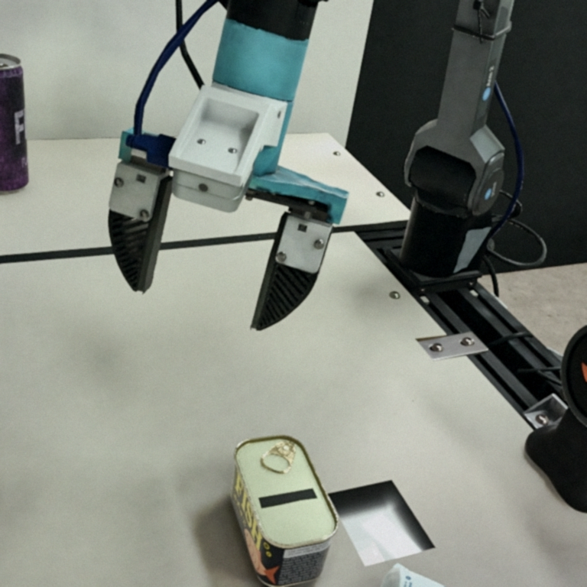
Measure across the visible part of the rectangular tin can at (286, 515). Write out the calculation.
Physical span ≈ 10.9 cm
Edges: (260, 437), (309, 580)
Span in the image = √((309 − 260)² + (580 − 437)²) = 151 px
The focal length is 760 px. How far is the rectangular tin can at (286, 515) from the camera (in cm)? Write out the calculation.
Distance from the camera = focal length × physical span ÷ span in the image = 760 × 10.9 ÷ 151 = 54.9 cm
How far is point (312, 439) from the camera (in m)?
0.655
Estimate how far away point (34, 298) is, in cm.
76.6
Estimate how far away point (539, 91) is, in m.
2.197
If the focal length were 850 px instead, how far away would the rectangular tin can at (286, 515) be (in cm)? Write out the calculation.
Distance from the camera = focal length × physical span ÷ span in the image = 850 × 10.9 ÷ 151 = 61.4 cm
